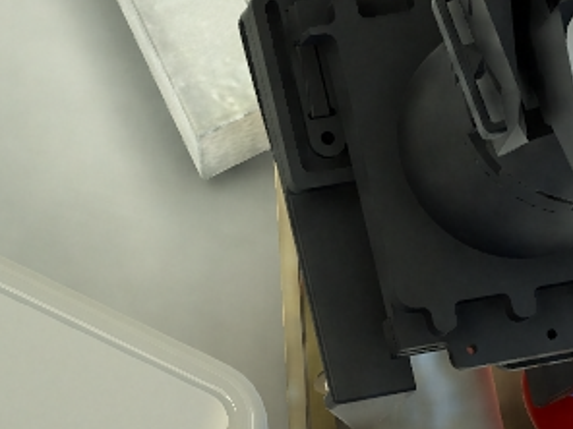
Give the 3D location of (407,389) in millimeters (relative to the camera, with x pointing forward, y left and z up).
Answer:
(1079, -29, -42)

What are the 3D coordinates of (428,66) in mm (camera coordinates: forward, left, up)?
(1053, -33, 34)

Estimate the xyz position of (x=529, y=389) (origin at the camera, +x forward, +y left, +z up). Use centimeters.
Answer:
(116.9, -6.2, -4.5)

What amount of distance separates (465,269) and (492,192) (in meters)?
0.04

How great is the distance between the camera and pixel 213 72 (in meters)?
1.23

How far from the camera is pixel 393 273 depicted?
41.72 inches

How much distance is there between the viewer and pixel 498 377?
1209mm

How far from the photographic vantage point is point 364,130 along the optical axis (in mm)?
1066

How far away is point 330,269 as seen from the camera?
1081 mm

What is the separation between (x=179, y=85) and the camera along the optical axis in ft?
4.02

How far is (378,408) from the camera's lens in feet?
3.60

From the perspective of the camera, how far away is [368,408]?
1093 millimetres

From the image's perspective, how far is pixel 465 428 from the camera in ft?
3.81
